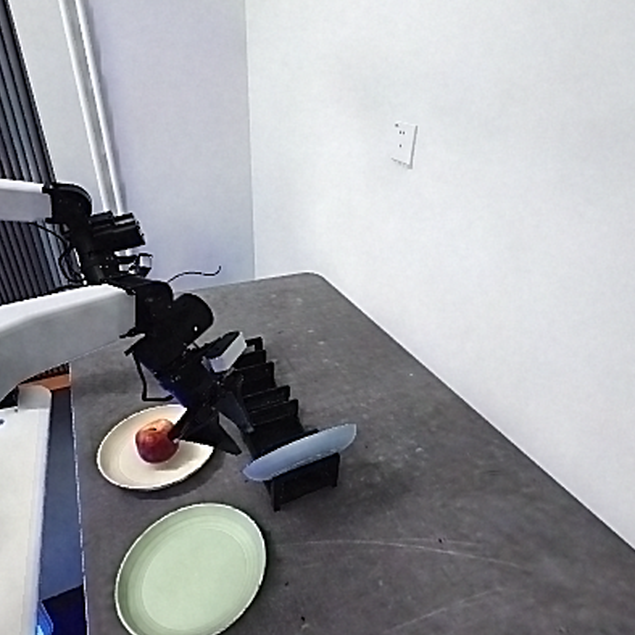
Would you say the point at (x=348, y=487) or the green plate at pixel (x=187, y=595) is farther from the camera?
the point at (x=348, y=487)
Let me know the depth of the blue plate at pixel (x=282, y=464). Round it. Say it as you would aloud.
twenty-five inches
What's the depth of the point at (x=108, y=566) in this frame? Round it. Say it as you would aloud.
twenty-five inches
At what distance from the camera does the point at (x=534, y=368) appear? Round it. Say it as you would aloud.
thirty inches
